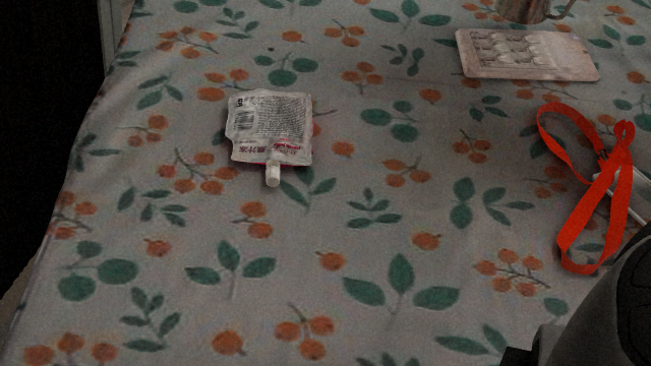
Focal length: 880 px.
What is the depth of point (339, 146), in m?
0.962
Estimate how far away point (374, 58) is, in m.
1.094
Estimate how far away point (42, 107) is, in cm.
137.8
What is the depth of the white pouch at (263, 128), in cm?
95.1
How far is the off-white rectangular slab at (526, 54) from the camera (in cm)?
112.9
